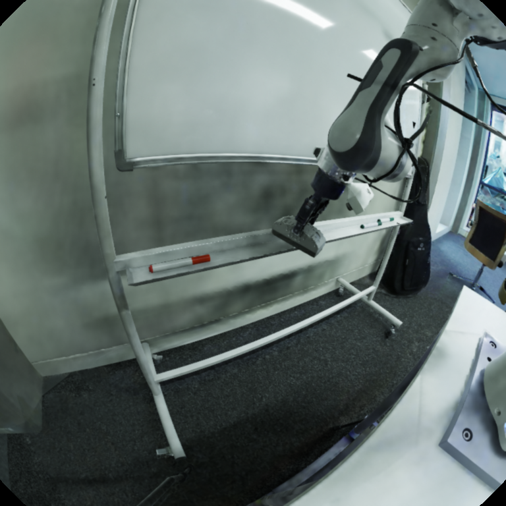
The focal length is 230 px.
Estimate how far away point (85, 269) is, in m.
0.665
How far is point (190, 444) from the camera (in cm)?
63.5
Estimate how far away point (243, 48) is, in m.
0.356
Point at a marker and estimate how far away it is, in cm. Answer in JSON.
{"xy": [153, 267], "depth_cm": 44.9}
